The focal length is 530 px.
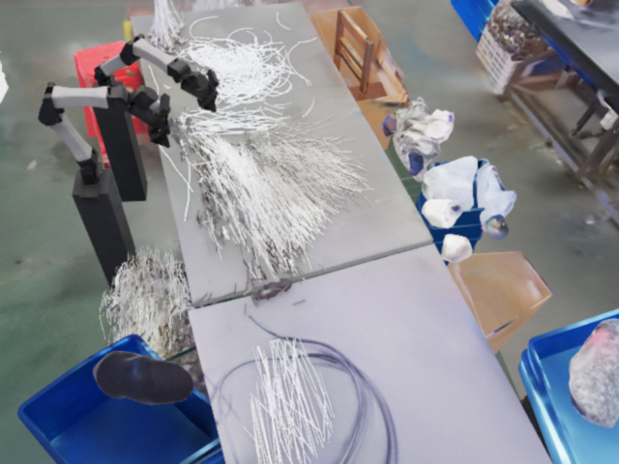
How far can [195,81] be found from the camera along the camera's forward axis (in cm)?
216.5

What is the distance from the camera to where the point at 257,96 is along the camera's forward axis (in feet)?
8.485

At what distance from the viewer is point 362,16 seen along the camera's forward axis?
3.417m

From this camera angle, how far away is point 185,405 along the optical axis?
6.231 feet

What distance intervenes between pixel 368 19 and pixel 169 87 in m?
1.422

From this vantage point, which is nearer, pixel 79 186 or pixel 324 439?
pixel 324 439

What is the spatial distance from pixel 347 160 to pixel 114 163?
1322 millimetres

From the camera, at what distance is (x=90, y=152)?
206.5cm

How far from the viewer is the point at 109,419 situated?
195.9 centimetres

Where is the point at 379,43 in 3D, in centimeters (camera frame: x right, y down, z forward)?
(42.6, -114.3, 321.4)

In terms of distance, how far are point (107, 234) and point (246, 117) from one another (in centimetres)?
83.2

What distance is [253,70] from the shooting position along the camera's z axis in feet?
8.848

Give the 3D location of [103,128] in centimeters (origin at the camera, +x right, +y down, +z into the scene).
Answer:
(-103.2, -52.2, 265.5)

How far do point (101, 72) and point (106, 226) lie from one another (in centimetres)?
72.5

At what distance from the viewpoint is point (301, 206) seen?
2186mm

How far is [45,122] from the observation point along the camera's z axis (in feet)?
6.158

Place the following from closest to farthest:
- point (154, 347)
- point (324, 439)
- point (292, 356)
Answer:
1. point (324, 439)
2. point (292, 356)
3. point (154, 347)

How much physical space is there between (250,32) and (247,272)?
162.8 centimetres

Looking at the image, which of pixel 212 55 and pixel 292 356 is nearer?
pixel 292 356

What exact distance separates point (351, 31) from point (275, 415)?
1.961m

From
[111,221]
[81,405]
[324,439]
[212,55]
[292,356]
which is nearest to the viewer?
[324,439]

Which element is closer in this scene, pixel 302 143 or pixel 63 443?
pixel 63 443

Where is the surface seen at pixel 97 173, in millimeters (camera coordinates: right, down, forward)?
(-872, -240, 2172)
